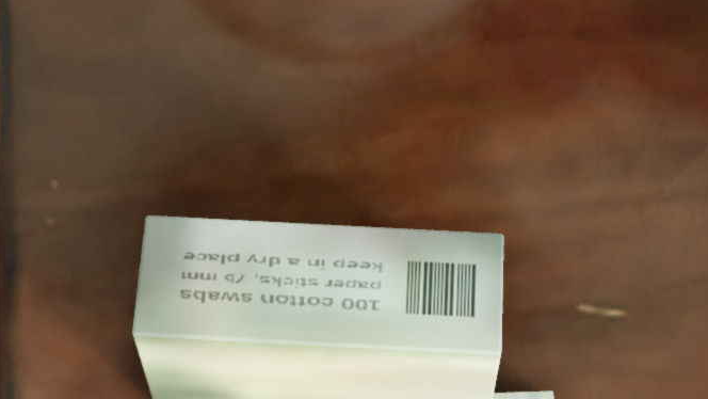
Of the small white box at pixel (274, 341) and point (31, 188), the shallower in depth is the small white box at pixel (274, 341).
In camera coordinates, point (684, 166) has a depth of 58.9 centimeters.
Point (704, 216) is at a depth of 58.1 centimeters.
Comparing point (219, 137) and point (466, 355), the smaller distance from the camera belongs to point (466, 355).
